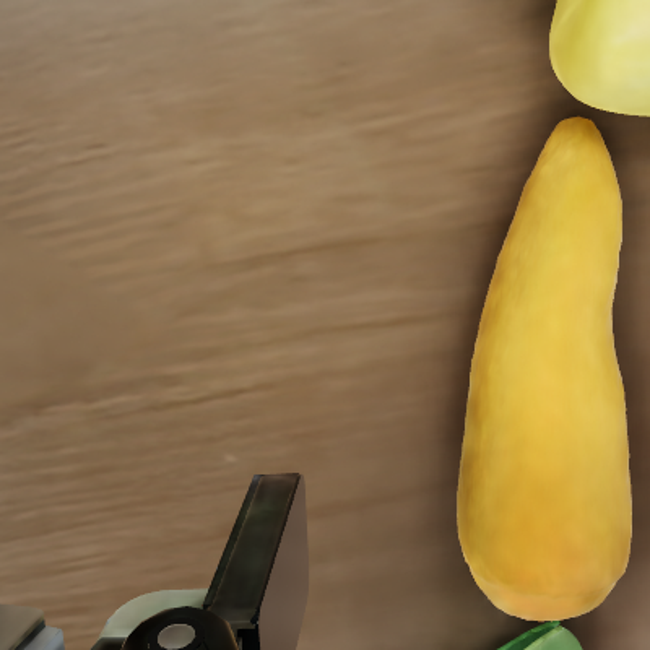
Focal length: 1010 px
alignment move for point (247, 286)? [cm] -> Left: 5.2 cm and up: 1.3 cm
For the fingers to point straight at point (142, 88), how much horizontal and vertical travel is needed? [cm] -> Left: 7.2 cm and up: 5.7 cm
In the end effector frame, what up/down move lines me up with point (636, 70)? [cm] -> Up: 6.5 cm
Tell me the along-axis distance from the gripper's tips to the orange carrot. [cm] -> 5.0 cm
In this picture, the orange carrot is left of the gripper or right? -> Right
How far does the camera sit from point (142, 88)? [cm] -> 21.9 cm
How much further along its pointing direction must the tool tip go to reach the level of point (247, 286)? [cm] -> 8.1 cm
